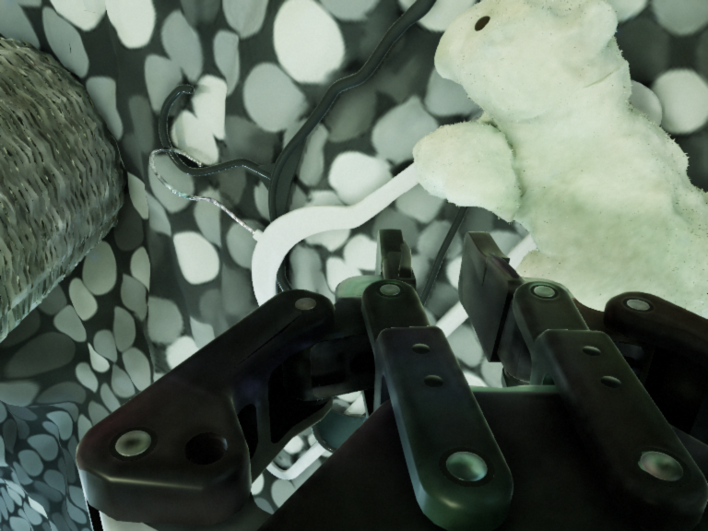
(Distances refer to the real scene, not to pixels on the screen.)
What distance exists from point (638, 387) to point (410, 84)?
26.6cm

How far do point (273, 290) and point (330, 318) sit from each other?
0.320m

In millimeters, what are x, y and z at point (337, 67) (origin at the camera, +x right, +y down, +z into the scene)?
(-9, -115, 344)

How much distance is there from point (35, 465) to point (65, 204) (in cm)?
51.0

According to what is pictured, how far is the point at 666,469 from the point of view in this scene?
76 mm

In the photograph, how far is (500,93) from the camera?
0.800ft

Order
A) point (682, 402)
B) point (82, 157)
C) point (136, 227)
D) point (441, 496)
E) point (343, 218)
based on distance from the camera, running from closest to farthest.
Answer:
point (441, 496) < point (682, 402) < point (343, 218) < point (82, 157) < point (136, 227)

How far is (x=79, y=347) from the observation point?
0.650 metres

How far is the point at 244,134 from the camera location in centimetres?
38.9

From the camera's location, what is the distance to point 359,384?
129 mm

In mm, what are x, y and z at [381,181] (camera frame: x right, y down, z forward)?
(17, -52, 366)

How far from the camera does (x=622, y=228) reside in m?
0.237

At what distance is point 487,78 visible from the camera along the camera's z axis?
0.246m

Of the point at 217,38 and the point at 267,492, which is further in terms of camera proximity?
the point at 267,492

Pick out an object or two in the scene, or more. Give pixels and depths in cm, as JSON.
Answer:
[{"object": "white clothes hanger", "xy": [265, 248], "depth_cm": 41.8}]

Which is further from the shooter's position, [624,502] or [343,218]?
[343,218]

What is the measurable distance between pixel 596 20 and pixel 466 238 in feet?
0.373

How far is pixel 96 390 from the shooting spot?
654mm
